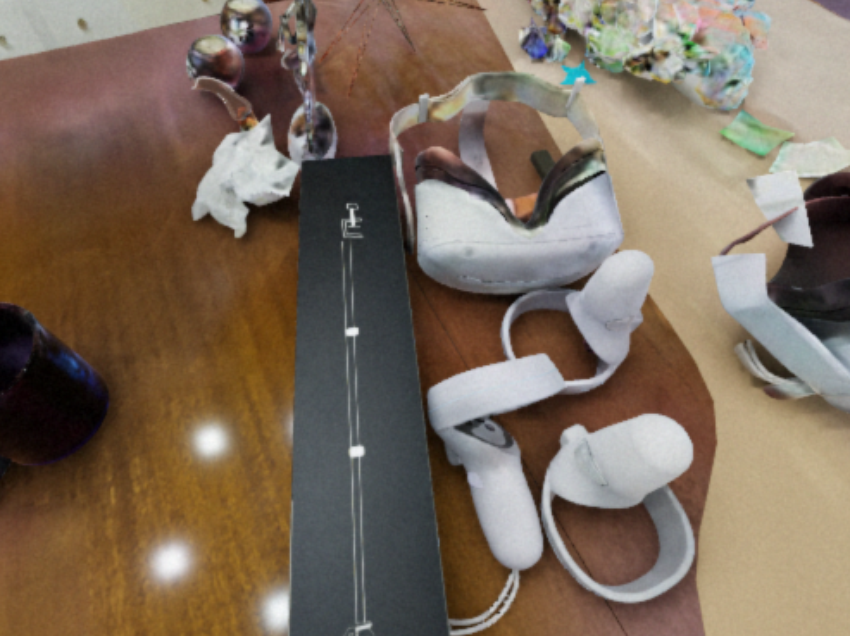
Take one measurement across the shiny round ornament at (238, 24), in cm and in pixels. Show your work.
Real span ≈ 6.5 cm
Edges: (219, 24), (271, 24)
Apparent span = 271 - 219 = 52 px
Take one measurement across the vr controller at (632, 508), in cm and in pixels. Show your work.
Real span ≈ 9.5 cm
Edges: (541, 510), (682, 507)
Apparent span = √((682 - 541)² + (510 - 507)²) = 141 px
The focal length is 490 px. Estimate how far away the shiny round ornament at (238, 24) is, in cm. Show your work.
Depth = focal length · real span / apparent span = 490 · 6.5 / 52 = 61.2 cm
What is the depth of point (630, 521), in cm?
34.5
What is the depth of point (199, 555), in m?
0.330
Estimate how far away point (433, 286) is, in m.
0.452
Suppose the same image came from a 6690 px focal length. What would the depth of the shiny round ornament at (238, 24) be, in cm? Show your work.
Depth = focal length · real span / apparent span = 6690 · 6.5 / 52 = 836.2 cm
